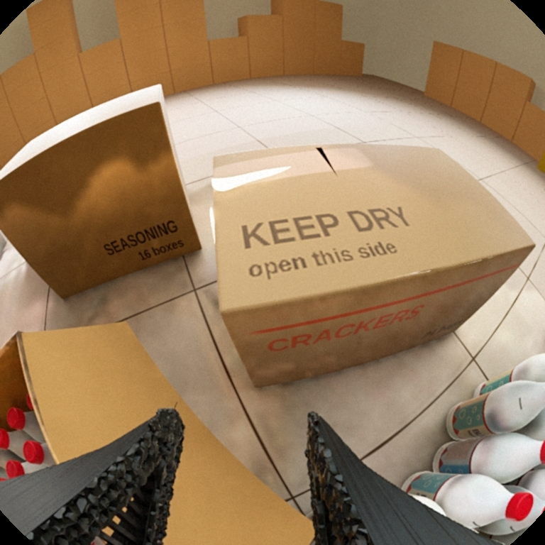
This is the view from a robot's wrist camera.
The spot at (23, 188) is more remote from the camera than the large white bottle near (488, 409) by 50 mm.
Between the closed brown carton near (360, 270) and the spot at (139, 358), the one lying at greater depth is the spot at (139, 358).
The vector from the closed brown carton near (360, 270) to the large white bottle near (488, 409) has a length of 284 mm.
The distance from the spot at (173, 198) to the spot at (139, 358) is 289 mm.
